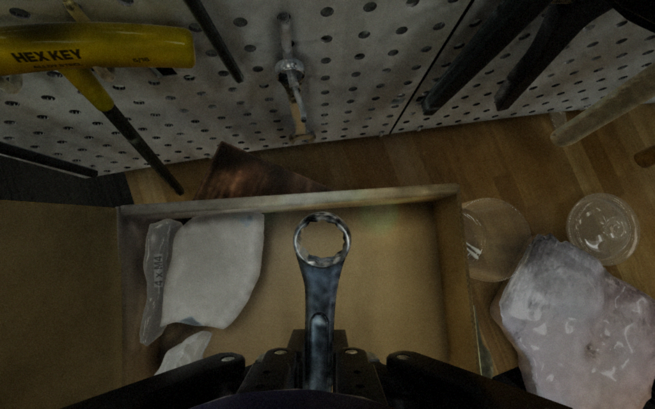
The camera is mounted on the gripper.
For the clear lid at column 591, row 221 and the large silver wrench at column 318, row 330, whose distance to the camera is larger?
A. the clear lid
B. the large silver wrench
A. the clear lid
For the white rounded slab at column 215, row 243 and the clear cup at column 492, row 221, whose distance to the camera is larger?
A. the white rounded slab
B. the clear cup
B. the clear cup
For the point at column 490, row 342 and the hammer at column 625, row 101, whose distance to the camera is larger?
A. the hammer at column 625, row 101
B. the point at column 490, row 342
B. the point at column 490, row 342
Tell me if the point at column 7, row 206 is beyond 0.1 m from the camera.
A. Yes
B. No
A. Yes
